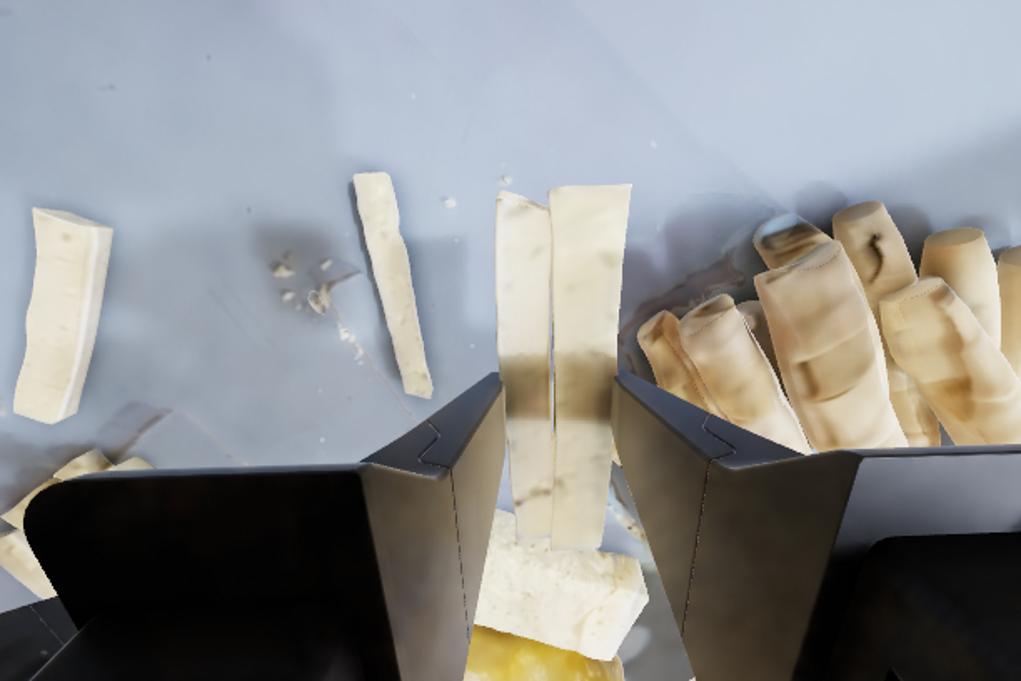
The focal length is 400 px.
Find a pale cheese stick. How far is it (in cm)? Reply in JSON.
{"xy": [518, 363], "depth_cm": 9.5}
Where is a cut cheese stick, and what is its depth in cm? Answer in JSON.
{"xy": [593, 234], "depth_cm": 8.6}
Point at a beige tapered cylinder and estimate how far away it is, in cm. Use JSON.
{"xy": [946, 337], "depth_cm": 16.1}
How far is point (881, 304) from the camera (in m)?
0.172
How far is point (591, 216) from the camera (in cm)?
8.4
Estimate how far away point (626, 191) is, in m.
0.083
